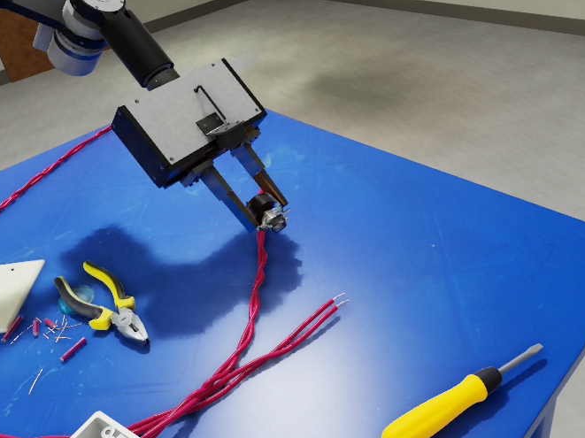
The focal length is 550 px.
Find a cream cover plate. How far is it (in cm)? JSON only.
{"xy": [6, 295], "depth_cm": 60.5}
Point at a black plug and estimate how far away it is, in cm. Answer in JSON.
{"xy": [270, 207], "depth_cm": 57.5}
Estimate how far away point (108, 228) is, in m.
0.700
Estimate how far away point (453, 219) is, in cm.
63.6
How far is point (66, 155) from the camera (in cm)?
87.5
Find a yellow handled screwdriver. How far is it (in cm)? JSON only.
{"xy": [417, 427], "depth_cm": 40.1}
